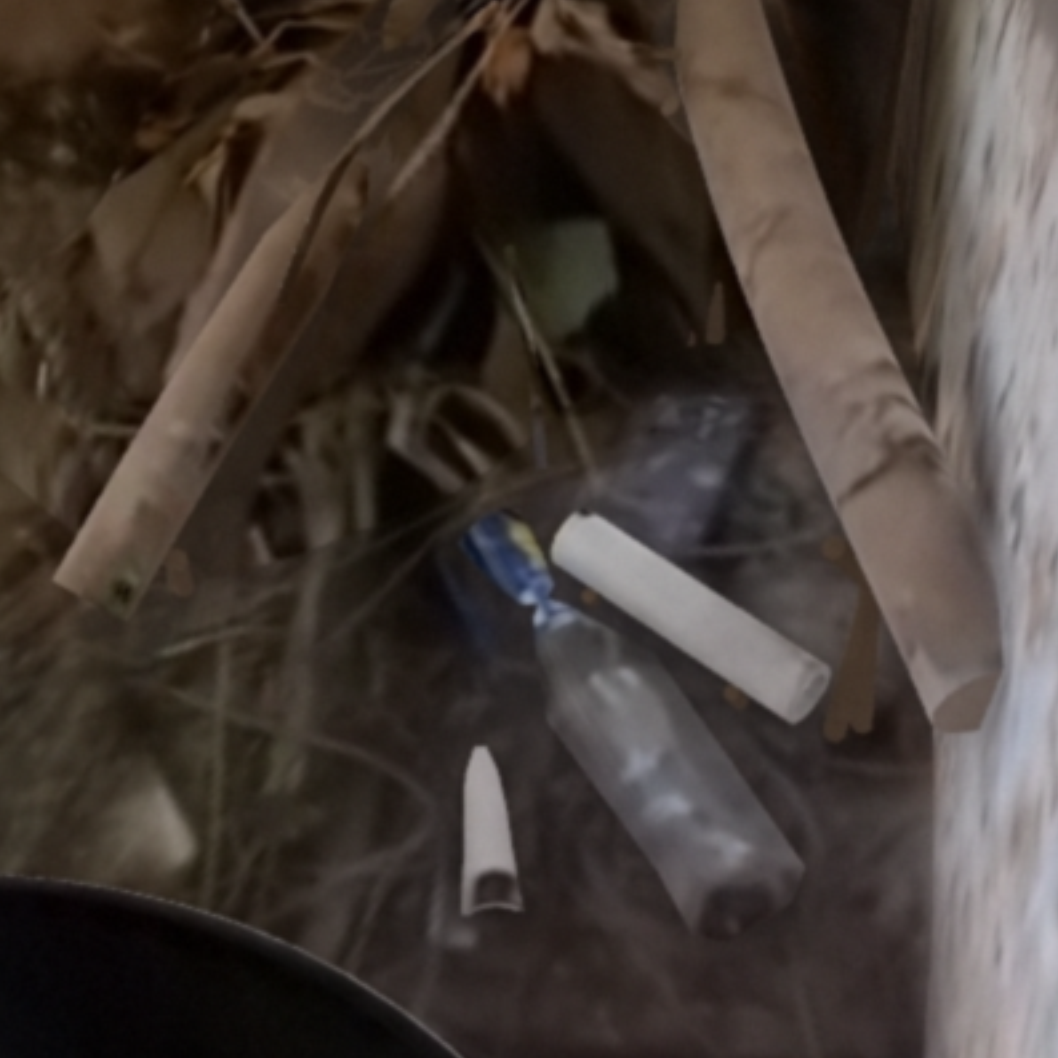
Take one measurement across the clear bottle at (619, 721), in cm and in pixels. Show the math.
Physical size ≈ 3.3 cm
Edges: (572, 754), (676, 683)
Size in the image = √((676 − 572)² + (754 − 683)²) = 126 px
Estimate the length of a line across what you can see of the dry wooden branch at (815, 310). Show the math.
Physical size ≈ 2.7 cm
Edges: (759, 333), (865, 291)
Size in the image = √((865 − 759)² + (333 − 291)²) = 114 px
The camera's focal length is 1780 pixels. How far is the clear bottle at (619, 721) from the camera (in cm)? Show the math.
Depth = focal length × physical size ÷ size in the image = 1780 × 3.3 ÷ 126 = 46.6 cm
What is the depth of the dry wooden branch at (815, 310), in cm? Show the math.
Depth = focal length × physical size ÷ size in the image = 1780 × 2.7 ÷ 114 = 42.2 cm
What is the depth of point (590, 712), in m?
0.46
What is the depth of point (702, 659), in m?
0.46
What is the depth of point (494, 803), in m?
0.46
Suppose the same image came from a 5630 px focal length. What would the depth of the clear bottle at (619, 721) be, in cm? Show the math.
Depth = focal length × physical size ÷ size in the image = 5630 × 3.3 ÷ 126 = 147.5 cm
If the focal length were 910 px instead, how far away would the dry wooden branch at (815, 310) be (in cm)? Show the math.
Depth = focal length × physical size ÷ size in the image = 910 × 2.7 ÷ 114 = 21.6 cm
